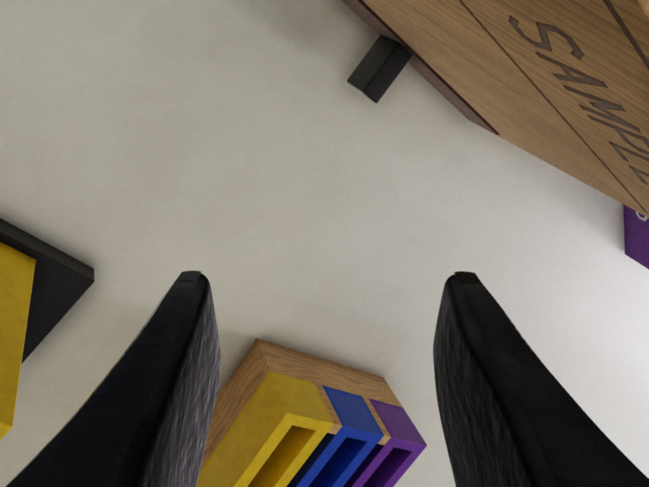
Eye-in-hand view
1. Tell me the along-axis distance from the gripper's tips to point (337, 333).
16.3 cm
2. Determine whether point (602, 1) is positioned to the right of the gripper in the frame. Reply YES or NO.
YES
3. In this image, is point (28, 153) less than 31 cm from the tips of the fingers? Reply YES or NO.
YES
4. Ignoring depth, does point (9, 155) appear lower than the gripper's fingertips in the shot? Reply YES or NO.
NO
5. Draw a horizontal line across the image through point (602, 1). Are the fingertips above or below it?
below
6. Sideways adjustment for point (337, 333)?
right 0.7 cm
